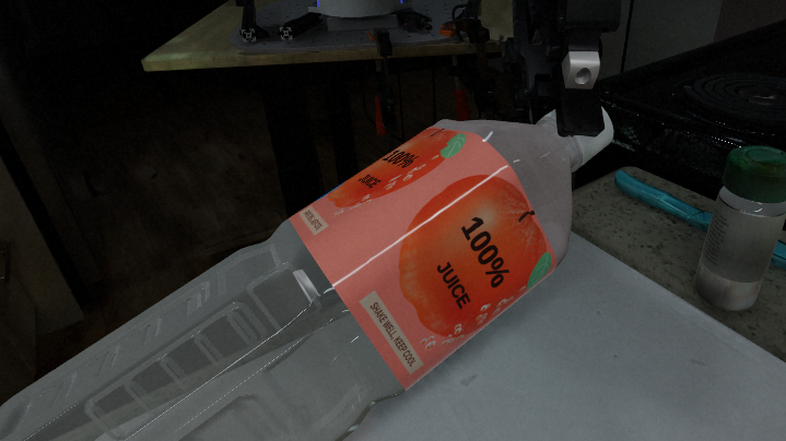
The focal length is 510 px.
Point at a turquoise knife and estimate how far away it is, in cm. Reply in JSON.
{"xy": [652, 194], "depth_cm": 47.6}
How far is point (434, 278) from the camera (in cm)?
19.6
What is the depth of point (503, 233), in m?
0.206
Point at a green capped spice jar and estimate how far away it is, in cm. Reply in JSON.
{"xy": [738, 239], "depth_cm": 33.0}
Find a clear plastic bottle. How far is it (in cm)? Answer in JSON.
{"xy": [238, 340], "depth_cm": 17.5}
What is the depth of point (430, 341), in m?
0.200
